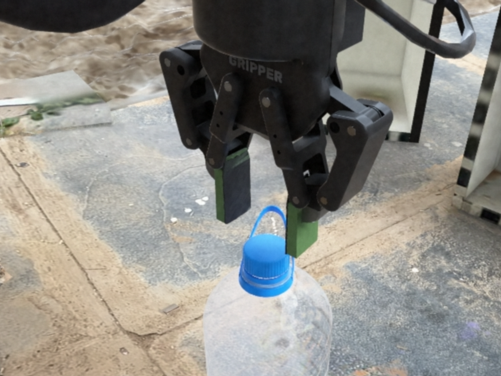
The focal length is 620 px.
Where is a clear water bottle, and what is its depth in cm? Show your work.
Pixel: (260, 318)
Endpoints: (206, 358), (329, 358)
Size in pixels = 329 - 206 = 123 px
Physical size ≈ 8.5 cm
Depth = focal length · physical size / size in pixels = 620 · 8.5 / 123 = 42.8 cm
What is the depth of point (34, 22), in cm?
28.1
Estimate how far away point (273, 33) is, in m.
0.279
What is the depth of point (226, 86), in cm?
32.6
